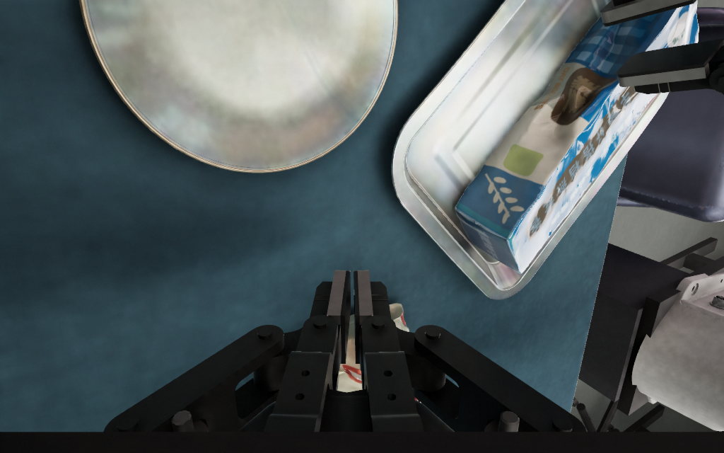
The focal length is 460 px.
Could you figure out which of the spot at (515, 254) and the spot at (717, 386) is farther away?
My answer is the spot at (717, 386).
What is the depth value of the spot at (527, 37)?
Roughly 11.4 inches from the viewpoint.
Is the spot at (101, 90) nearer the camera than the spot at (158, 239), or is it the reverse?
The spot at (101, 90) is in front.
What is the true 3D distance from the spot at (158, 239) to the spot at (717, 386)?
Estimated: 22.6 inches.
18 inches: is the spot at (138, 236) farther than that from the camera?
No.
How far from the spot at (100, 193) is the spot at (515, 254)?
Estimated: 8.9 inches.
